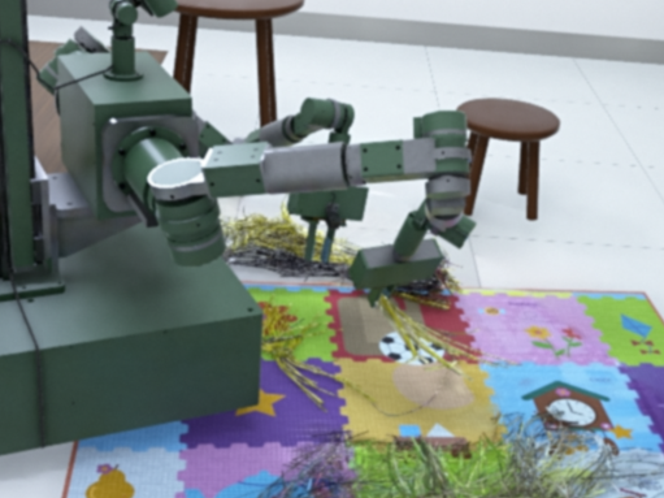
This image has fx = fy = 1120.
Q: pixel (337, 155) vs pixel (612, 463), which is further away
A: Pixel (612, 463)
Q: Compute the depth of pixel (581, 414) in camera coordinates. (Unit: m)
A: Roughly 2.16 m
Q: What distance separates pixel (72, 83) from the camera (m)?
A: Roughly 1.84 m
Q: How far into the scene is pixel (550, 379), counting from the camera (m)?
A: Roughly 2.27 m
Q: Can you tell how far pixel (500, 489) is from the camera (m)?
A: Roughly 1.90 m
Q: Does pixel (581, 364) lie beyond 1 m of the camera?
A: Yes
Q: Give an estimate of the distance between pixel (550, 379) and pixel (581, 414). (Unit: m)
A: Roughly 0.13 m
